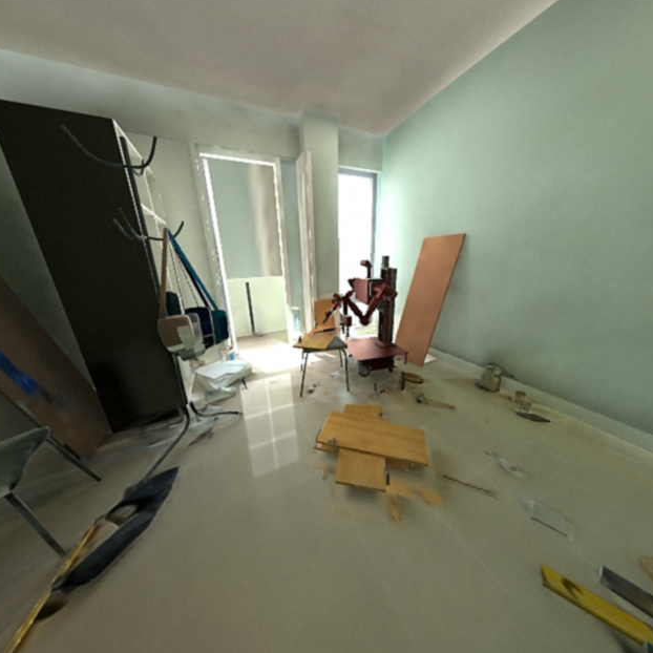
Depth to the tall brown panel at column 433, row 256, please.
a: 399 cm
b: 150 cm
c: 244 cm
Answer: c
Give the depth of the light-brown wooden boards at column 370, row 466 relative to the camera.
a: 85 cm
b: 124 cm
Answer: b
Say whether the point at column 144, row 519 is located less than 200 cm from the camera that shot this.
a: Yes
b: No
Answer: a
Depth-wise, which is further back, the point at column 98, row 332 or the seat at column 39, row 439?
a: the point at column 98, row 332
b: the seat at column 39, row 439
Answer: a
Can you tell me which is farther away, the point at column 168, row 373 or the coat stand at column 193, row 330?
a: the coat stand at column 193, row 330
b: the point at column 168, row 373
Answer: b
